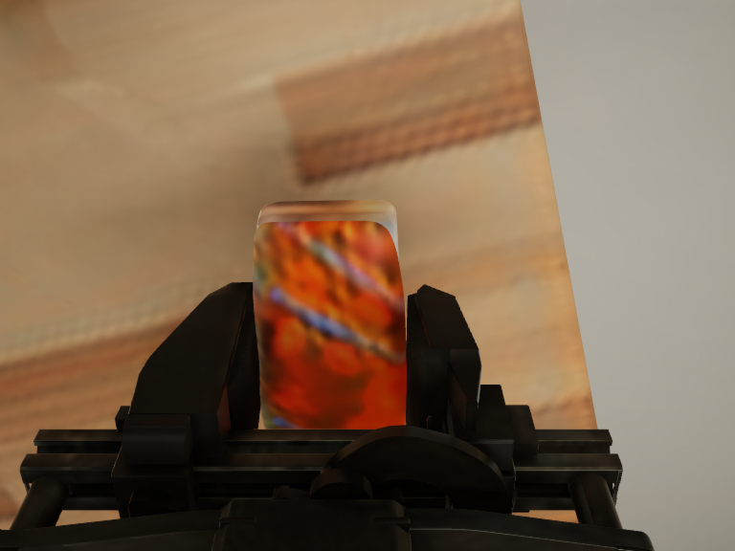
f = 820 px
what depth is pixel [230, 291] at Approx. 168 mm.
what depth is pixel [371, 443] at Approx. 120 mm.
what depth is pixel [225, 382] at Approx. 139 mm.
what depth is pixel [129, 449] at Approx. 129 mm.
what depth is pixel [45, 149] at Approx. 212 mm.
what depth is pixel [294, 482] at Approx. 136 mm.
